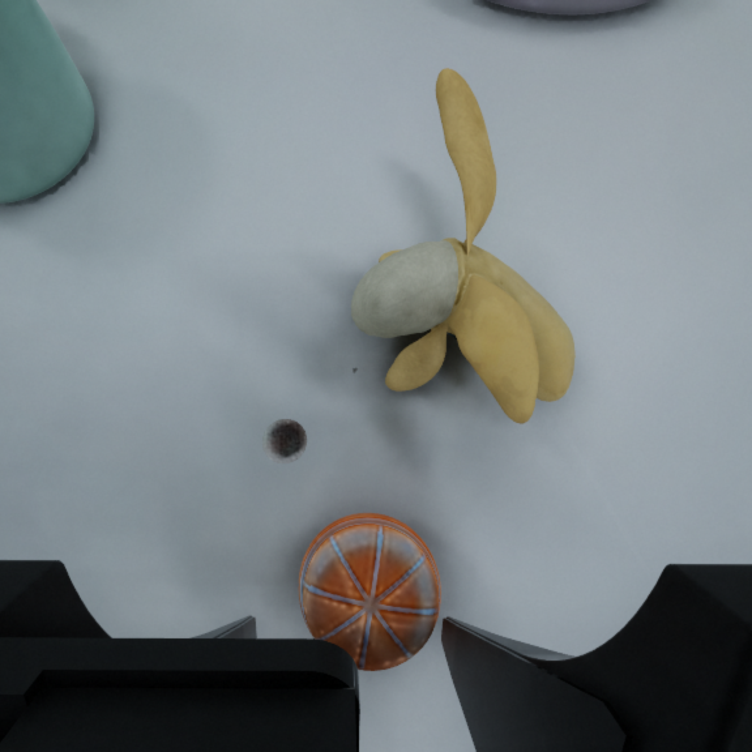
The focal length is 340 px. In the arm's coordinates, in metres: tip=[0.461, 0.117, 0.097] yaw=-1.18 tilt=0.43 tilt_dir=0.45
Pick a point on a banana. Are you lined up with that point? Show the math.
Banana: at (436, 280)
Going straight down, the gripper lands at: (349, 598)
Offset right in the image ~ 0.034 m
Offset up in the image ~ 0.136 m
Image right, in the arm's axes = (cos(yaw), sin(yaw)) = (cos(-1.18), sin(-1.18)) = (0.381, -0.925)
Image up, in the arm's axes = (-sin(yaw), cos(yaw)) = (0.925, 0.381)
Move = offset right * image right + offset up * image up = 0.034 * (0.381, -0.925) + 0.136 * (0.925, 0.381) = (0.139, 0.020) m
Target = tip + move = (0.461, 0.117) + (0.139, 0.020) = (0.600, 0.137) m
Distance to move = sqrt(0.139**2 + 0.020**2) = 0.140 m
Lined up (within 0.02 m)? 0.140 >= 0.02, so no
